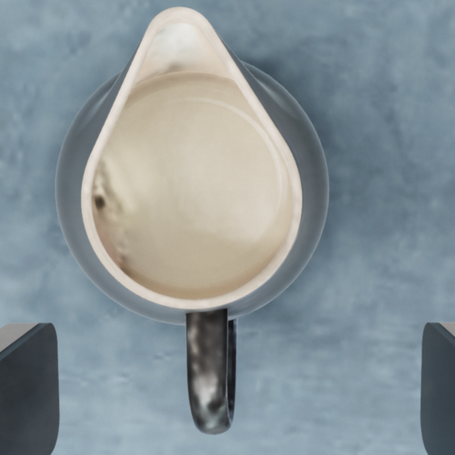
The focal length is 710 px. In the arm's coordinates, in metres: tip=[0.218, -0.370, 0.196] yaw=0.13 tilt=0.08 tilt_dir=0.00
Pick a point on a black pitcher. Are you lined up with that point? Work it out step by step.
Black pitcher: pixel (162, 174)
Going straight down, the gripper lands at: (219, 254)
Gap right in the picture ~ -0.021 m
Gap up in the picture ~ 0.031 m
Picture right, in the arm's axes = (cos(yaw), sin(yaw)) = (cos(0.13), sin(0.13)) = (0.992, 0.130)
Picture up, in the arm's axes = (-sin(yaw), cos(yaw)) = (-0.130, 0.992)
Move = gap right * picture right + gap up * picture up = -0.021 * (0.992, 0.130) + 0.031 * (-0.130, 0.992) = (-0.025, 0.028) m
Goal = tip + move = (0.218, -0.370) + (-0.025, 0.028) = (0.193, -0.342) m
Length of the move = sqrt((-0.025)**2 + 0.028**2) = 0.038 m
Lined up (within 0.02 m)? 0.038 >= 0.02, so no
